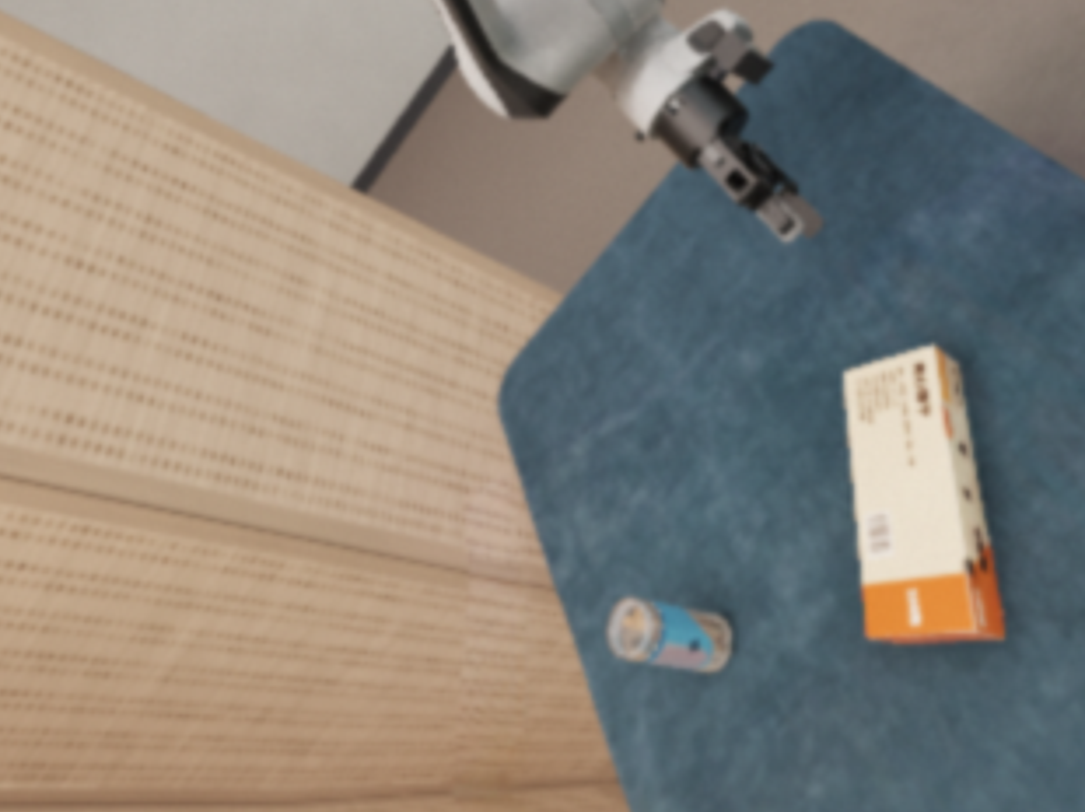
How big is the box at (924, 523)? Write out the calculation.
Physical span ≈ 22.9 cm
Edge pixels: (910, 351), (935, 640)
Apparent span = √((935 - 910)² + (640 - 351)²) = 290 px
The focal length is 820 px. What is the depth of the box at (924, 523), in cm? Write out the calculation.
Distance = focal length × physical span / apparent span = 820 × 22.9 / 290 = 64.8 cm
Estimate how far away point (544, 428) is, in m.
1.117
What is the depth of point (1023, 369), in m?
0.686
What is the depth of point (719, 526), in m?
0.846
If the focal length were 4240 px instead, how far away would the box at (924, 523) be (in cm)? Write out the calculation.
Distance = focal length × physical span / apparent span = 4240 × 22.9 / 290 = 334.8 cm
